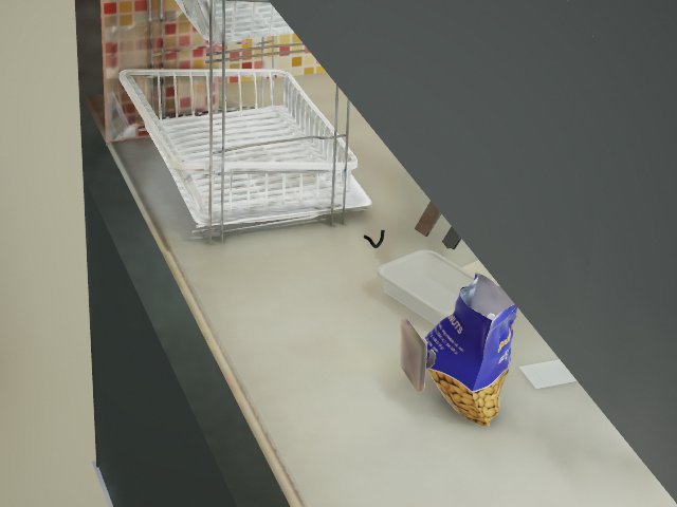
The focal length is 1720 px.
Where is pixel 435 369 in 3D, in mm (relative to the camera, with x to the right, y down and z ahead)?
(134, 160, 2382)

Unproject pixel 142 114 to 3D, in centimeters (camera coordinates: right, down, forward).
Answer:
(-32.9, -23.3, 288.4)

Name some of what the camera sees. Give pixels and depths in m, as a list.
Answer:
- white dish drying rack [248,23]: 2.710 m

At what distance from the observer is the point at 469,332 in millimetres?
2343

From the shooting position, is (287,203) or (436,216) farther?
(287,203)

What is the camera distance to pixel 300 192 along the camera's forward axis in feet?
9.29

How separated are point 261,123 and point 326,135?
0.589 feet

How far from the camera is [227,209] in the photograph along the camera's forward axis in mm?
2817

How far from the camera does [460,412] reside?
7.866 ft

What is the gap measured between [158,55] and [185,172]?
0.37m

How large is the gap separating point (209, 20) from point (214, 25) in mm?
23

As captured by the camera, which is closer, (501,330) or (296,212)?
(501,330)

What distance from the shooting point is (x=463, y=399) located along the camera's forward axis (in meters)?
2.37

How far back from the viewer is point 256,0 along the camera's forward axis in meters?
2.63

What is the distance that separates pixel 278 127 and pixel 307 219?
28.5cm

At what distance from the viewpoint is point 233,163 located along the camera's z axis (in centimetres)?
275.5

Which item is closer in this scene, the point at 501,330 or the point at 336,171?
the point at 501,330

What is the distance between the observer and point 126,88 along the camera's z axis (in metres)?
2.98
